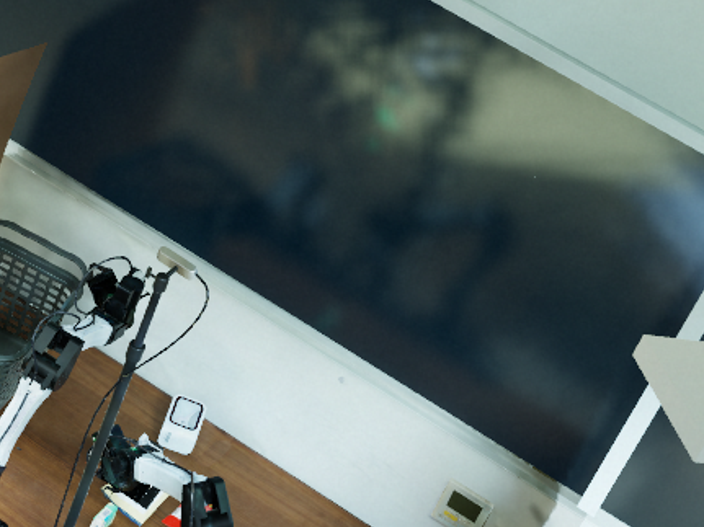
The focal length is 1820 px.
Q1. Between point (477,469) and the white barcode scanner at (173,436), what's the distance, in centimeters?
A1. 75 cm

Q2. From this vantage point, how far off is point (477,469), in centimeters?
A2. 428 cm

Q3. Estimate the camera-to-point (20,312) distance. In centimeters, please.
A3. 448 cm

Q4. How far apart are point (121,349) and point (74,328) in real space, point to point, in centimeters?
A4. 66 cm

